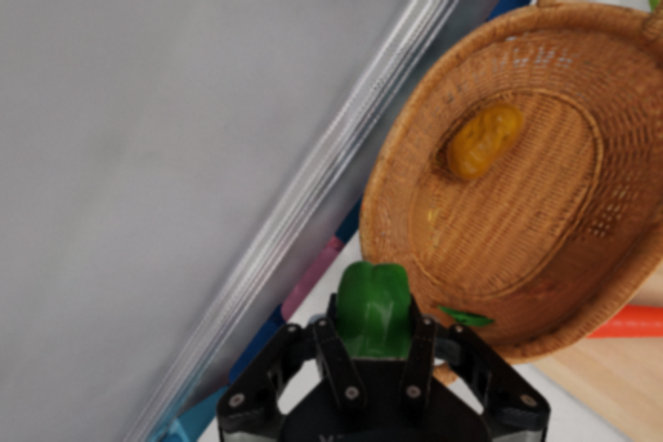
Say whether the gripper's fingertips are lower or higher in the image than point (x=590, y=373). higher
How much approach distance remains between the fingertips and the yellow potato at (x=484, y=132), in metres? 0.085 metres
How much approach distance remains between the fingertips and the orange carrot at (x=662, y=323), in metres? 0.017 metres
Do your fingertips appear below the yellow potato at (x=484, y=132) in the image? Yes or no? yes
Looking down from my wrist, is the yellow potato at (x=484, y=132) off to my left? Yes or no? no
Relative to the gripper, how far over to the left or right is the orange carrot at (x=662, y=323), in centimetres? 28.0 centimetres right
